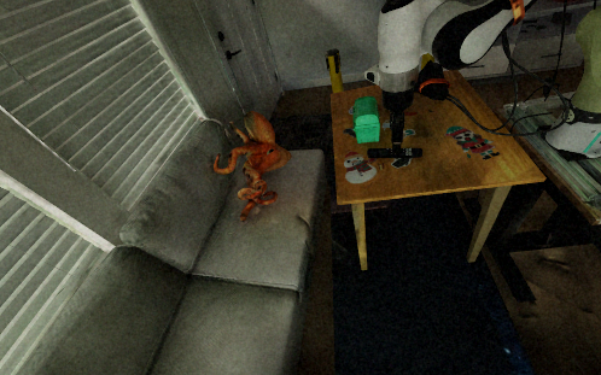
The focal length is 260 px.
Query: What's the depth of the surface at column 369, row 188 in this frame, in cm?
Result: 73
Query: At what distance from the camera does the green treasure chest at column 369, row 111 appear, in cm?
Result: 80
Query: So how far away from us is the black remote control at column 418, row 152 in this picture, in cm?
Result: 76
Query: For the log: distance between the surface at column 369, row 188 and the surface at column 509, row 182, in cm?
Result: 33
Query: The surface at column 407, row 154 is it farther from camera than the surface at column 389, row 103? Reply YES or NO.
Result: YES
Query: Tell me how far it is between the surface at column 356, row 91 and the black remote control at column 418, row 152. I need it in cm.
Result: 46
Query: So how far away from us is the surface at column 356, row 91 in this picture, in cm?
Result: 109
